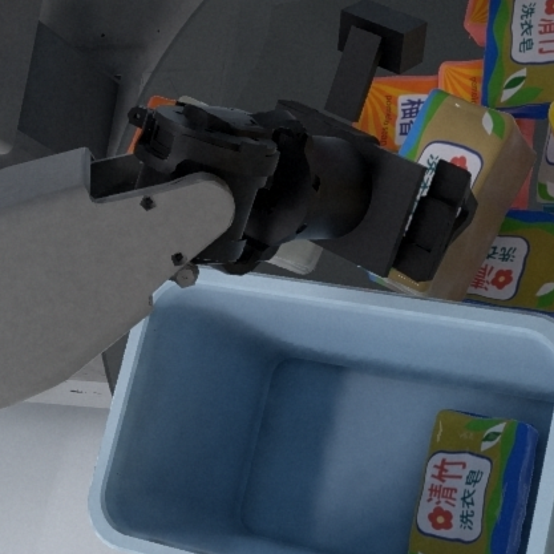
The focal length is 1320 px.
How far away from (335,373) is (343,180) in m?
0.278

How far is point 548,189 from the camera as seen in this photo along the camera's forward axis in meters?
0.896

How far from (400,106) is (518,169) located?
117mm

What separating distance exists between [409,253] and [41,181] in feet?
0.717

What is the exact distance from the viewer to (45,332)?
60.7cm

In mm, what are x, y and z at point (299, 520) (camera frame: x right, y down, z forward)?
(16, 170, 932)

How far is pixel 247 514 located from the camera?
0.949m

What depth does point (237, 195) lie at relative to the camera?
619 millimetres

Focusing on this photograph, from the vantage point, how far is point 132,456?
840 mm

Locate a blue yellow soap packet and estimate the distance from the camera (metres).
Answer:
[474, 518], 0.847 metres

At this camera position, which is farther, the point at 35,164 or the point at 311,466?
the point at 311,466

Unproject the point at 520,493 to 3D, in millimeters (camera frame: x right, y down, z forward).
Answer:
(155, 138, 850)

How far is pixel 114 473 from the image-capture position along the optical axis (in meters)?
0.826

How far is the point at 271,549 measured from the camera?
883 mm

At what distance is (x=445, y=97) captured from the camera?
861 millimetres

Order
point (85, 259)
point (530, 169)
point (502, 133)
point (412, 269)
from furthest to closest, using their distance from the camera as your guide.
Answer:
point (530, 169)
point (502, 133)
point (412, 269)
point (85, 259)

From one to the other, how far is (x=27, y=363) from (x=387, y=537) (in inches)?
14.70

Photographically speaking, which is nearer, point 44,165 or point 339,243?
point 44,165
